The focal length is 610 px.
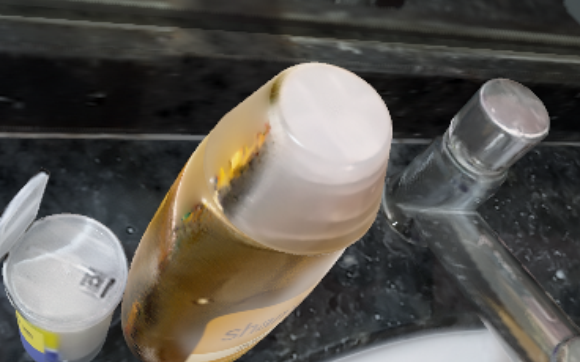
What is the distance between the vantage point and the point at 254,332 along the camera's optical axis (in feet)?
0.597

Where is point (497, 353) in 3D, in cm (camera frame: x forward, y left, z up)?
(33.1, -11.0, -9.2)

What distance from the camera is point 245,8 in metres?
0.249

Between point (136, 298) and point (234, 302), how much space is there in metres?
0.032

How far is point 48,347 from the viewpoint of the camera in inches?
7.40

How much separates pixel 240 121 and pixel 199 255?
0.036 metres

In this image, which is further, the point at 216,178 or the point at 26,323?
the point at 26,323

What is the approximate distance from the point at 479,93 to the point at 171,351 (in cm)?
15.3

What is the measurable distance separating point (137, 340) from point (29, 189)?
6.0 centimetres

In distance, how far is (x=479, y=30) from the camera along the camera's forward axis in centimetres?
29.3

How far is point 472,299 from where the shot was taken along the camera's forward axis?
24.4 centimetres

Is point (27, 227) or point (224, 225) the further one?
point (27, 227)

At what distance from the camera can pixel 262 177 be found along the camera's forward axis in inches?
4.94

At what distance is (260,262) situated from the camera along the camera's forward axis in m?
0.141

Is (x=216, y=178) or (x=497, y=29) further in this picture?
(x=497, y=29)

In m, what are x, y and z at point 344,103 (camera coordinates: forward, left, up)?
(0.128, -0.011, 0.016)

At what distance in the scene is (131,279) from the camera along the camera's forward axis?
17.1 cm
